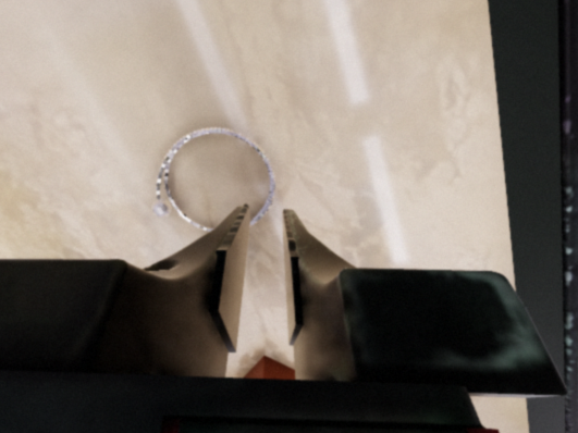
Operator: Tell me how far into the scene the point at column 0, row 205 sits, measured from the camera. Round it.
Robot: 18 cm
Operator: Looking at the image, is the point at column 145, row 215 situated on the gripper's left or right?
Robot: Left
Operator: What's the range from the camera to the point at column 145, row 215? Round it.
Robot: 18 cm
